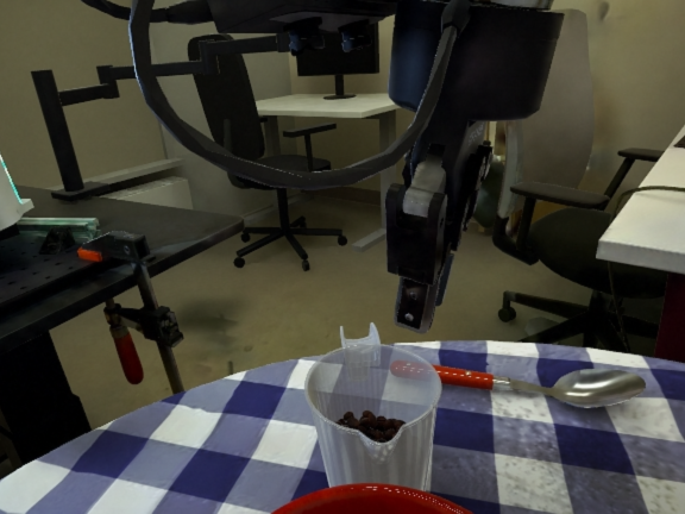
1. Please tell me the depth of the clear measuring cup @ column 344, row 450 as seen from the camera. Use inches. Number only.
10.6
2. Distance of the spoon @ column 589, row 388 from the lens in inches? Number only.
15.6
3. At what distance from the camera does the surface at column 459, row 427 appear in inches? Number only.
14.6
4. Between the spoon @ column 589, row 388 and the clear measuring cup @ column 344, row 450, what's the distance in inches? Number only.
9.2
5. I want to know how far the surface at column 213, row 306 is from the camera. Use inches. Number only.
82.9
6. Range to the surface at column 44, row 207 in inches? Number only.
30.7
